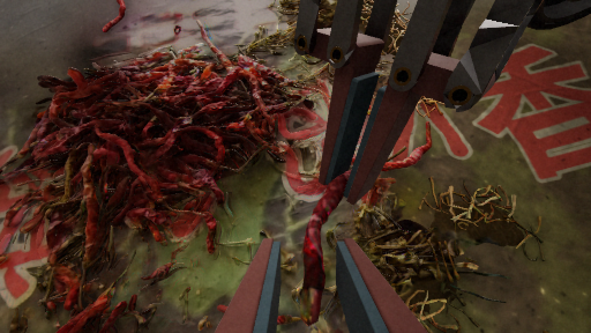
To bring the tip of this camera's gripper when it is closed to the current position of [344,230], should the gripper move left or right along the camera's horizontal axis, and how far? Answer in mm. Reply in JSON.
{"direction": "right", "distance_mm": 47}

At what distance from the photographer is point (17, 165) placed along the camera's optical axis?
0.996 ft

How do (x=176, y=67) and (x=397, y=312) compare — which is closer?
(x=397, y=312)

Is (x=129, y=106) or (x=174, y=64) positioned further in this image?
(x=174, y=64)

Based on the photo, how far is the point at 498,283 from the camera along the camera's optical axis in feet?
0.786

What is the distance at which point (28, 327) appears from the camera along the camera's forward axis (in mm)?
234

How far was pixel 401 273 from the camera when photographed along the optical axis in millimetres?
243

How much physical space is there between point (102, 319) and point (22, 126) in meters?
0.284

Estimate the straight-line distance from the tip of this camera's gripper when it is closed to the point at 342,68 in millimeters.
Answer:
82

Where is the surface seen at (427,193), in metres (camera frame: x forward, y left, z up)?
(0.277, -0.149, -0.031)

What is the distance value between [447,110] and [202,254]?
350 millimetres

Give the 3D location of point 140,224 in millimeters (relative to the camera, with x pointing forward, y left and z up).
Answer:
(266, 168, -63)

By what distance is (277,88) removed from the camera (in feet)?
1.080

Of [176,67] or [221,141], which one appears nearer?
[221,141]

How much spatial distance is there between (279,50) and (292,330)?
0.364m

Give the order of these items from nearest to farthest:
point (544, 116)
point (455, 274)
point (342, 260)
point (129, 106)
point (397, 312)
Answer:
1. point (397, 312)
2. point (342, 260)
3. point (455, 274)
4. point (129, 106)
5. point (544, 116)

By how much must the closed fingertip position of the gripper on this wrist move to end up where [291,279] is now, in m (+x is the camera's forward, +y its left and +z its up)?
(0.147, 0.010, -0.073)

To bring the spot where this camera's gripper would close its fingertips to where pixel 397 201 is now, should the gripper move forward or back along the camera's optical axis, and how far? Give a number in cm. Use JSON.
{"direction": "forward", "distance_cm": 17.5}

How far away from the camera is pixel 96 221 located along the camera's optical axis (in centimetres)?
26.1

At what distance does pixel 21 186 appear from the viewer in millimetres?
292

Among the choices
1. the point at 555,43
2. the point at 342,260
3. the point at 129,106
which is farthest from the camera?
the point at 555,43

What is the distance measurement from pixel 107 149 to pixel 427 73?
1.037 ft

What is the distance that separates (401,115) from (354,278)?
6.3 centimetres

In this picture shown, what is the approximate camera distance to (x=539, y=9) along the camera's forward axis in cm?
31.5

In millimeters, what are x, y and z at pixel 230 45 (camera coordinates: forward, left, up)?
(387, 102, 190)

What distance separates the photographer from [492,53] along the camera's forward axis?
67 millimetres

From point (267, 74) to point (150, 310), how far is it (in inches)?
11.85
